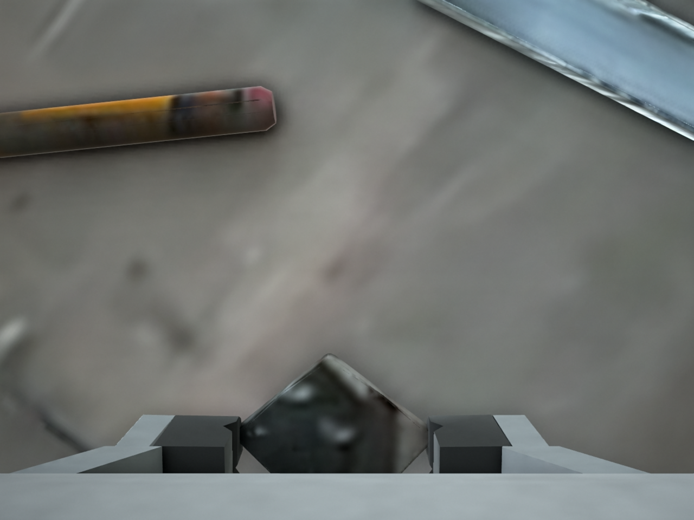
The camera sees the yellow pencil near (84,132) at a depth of 14.5 cm.
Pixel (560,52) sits 14.9 cm from the camera.
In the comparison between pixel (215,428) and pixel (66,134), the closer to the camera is pixel (215,428).
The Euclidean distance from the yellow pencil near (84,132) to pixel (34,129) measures 0.9 cm.
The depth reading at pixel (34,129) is 14.5 cm.
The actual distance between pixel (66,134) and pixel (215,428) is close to 6.8 cm.
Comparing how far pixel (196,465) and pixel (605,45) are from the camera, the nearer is pixel (196,465).
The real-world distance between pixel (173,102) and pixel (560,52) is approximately 7.3 cm.
